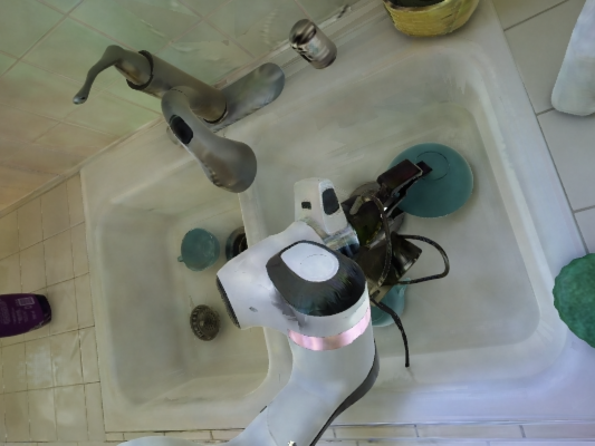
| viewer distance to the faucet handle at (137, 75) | 446 mm. |
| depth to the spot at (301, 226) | 435 mm. |
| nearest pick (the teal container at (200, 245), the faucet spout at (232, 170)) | The faucet spout. |
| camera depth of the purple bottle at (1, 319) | 731 mm. |
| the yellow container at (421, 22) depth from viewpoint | 403 mm. |
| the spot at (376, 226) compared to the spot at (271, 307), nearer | The spot at (271, 307). |
